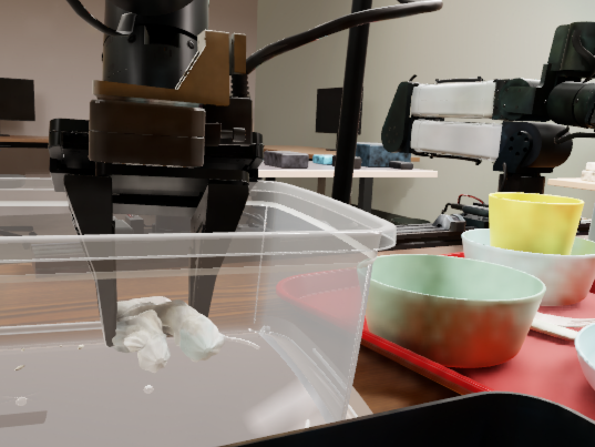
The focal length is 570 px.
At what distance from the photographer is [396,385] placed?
333 mm

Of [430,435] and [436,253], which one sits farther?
[436,253]

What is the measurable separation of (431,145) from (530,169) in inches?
7.31

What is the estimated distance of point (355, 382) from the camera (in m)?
0.335

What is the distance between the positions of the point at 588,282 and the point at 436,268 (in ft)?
0.471

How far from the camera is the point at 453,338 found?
1.088ft

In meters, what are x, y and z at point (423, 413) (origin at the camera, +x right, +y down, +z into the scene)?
(0.047, 0.070, 0.212)

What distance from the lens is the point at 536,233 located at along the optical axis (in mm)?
476

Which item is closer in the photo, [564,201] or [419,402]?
[419,402]

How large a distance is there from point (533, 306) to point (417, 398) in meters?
0.090

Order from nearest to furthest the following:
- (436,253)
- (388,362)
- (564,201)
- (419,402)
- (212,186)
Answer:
1. (212,186)
2. (419,402)
3. (388,362)
4. (564,201)
5. (436,253)

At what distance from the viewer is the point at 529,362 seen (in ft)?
1.195

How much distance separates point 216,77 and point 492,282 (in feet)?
0.919

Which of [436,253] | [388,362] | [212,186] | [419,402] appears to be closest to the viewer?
[212,186]

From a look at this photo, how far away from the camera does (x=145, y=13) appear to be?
10.75 inches

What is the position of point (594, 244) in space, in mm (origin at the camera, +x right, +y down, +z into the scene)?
(266, 19, 518)

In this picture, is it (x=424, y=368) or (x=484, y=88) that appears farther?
(x=484, y=88)

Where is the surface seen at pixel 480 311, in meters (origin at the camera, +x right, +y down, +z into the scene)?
(0.103, 0.049, 0.323)

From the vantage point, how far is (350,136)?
714mm

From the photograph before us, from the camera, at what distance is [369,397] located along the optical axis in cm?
31.7

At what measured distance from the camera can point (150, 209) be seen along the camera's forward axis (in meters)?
0.313

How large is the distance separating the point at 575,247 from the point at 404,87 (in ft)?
1.681

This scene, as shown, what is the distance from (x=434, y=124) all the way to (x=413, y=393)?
693 mm
